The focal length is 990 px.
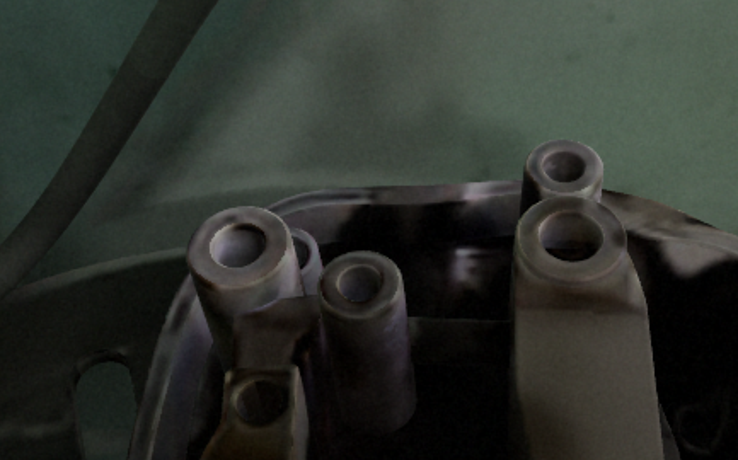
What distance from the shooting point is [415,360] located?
0.526ft

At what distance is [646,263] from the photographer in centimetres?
18.1

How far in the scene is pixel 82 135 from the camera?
21.4 cm

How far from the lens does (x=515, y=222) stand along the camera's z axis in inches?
7.49

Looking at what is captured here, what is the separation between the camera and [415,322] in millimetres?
161

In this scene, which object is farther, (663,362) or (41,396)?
(41,396)

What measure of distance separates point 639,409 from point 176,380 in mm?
77

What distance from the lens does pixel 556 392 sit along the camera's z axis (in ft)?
0.436

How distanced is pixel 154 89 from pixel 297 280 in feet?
0.214

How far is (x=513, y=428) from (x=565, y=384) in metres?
0.013

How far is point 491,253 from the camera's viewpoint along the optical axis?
19.1cm

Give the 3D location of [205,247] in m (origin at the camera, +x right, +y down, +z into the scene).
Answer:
(-0.025, 0.003, 0.150)

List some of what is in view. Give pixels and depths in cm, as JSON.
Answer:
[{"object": "cord", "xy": [123, 109], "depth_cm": 20.3}]

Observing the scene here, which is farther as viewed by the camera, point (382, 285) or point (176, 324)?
point (176, 324)

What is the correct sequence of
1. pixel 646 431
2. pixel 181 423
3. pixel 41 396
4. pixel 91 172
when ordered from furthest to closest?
pixel 41 396
pixel 91 172
pixel 181 423
pixel 646 431

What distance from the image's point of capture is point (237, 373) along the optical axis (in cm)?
13.6

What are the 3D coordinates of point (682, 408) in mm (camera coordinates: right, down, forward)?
(60, 34, 190)
